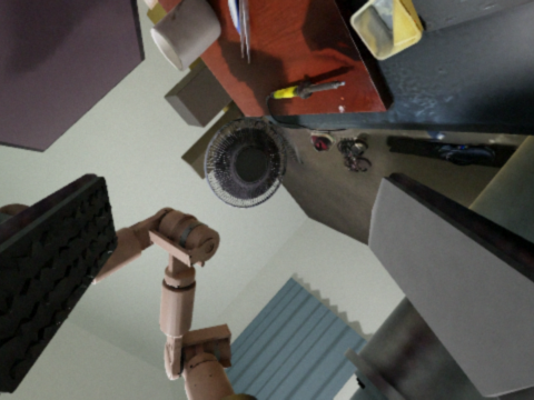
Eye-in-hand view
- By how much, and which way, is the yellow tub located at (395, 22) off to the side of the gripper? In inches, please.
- right by 5.7 inches
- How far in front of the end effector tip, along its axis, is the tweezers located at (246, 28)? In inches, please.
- around 16.5 inches
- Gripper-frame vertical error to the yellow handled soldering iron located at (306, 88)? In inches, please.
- up by 0.9 inches
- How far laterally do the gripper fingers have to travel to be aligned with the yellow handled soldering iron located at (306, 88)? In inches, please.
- right by 3.9 inches
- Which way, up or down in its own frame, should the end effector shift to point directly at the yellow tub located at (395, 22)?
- up
